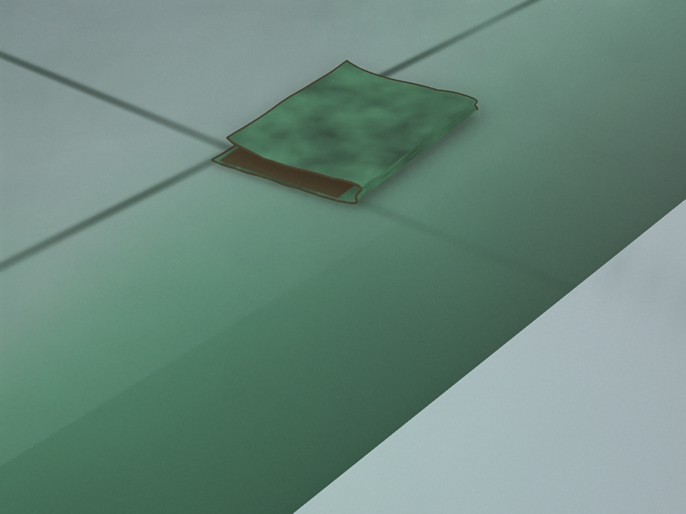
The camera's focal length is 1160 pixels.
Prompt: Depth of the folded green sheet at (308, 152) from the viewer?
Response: 33.5 cm.

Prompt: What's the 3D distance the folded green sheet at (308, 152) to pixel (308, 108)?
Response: 2.8 cm.

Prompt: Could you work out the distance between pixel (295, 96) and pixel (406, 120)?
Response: 3.8 cm.

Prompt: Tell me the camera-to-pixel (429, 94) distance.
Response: 36.3 cm.

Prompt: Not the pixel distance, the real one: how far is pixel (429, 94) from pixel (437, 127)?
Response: 2.3 cm.

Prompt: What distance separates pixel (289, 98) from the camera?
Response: 36.0 cm.

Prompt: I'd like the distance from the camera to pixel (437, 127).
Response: 34.4 cm.

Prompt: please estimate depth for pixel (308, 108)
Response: 35.8 cm.

